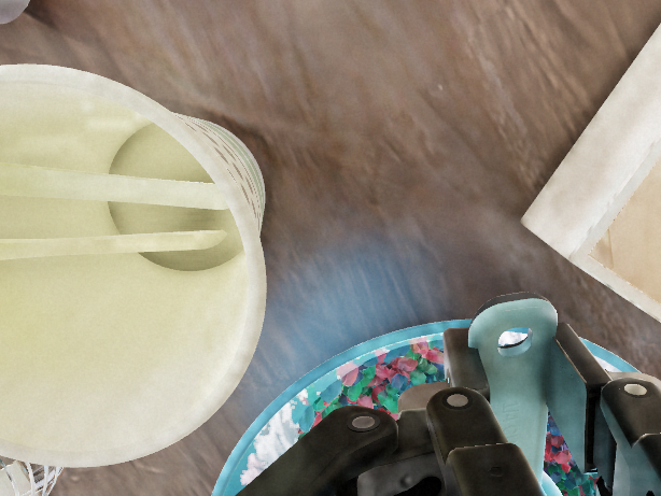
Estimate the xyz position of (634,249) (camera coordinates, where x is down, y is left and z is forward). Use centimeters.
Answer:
(0.0, -12.3, 24.9)

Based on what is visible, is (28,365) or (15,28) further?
(15,28)

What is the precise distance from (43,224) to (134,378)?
6.2 centimetres

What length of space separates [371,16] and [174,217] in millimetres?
105

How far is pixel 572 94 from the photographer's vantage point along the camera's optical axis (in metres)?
0.24

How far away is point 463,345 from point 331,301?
117 mm

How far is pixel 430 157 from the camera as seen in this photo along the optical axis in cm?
24.9

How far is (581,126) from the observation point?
0.24 m

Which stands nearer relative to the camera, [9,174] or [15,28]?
[9,174]

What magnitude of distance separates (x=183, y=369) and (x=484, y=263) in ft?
0.43

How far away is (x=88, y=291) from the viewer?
219 mm

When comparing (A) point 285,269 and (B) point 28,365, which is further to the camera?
(A) point 285,269

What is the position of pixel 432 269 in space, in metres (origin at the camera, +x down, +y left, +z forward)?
(0.009, -0.042, 0.259)

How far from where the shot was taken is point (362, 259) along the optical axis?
0.26m

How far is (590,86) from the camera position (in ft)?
0.79

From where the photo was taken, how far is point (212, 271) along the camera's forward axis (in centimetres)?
25.1

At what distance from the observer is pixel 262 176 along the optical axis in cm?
25.0

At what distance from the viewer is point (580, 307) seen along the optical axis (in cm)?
26.1

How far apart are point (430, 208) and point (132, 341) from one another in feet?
0.39

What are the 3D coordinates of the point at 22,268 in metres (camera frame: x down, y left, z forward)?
(0.006, 0.089, 0.199)

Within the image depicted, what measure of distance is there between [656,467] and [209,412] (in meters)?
0.10
